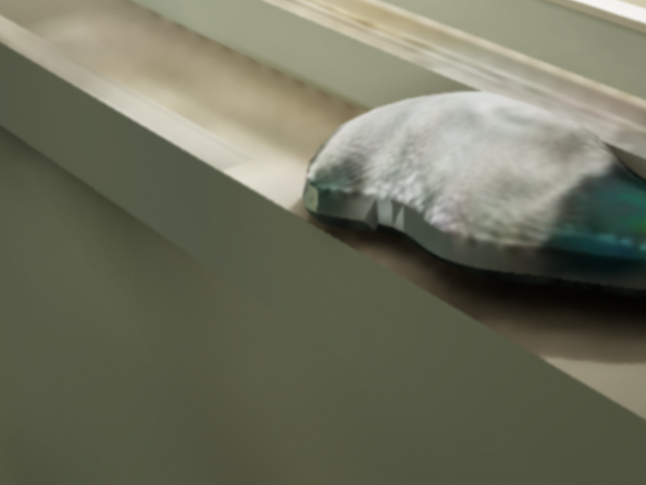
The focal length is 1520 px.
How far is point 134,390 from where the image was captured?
72.0 centimetres

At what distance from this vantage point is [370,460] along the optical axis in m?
0.548

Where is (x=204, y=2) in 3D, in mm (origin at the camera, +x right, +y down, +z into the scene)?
(-53, -108, 681)

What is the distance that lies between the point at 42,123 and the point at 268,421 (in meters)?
0.188

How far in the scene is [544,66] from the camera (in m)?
0.553

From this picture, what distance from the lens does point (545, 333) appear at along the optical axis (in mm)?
452

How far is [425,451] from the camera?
0.513 m

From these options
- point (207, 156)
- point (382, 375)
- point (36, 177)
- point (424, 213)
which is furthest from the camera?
point (36, 177)

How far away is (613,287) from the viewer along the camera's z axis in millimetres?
449

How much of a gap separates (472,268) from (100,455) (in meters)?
0.381

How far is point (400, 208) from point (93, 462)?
37.0 cm

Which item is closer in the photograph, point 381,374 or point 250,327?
point 381,374

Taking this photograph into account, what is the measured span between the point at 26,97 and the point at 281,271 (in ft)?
0.681

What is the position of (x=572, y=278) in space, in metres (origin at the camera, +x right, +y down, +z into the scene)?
(0.074, 0.011, 0.453)

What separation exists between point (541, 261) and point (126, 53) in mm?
287

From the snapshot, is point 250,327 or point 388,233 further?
point 250,327

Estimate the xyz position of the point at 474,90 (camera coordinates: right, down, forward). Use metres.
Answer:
(0.054, -0.054, 0.541)

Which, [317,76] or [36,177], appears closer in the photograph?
[317,76]

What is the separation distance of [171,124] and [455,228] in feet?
0.577

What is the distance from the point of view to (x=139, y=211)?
64.1cm

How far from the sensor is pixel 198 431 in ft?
2.205

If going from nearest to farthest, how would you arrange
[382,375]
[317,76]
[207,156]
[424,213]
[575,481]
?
[575,481]
[424,213]
[382,375]
[207,156]
[317,76]

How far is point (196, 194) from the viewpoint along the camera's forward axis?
1.937ft
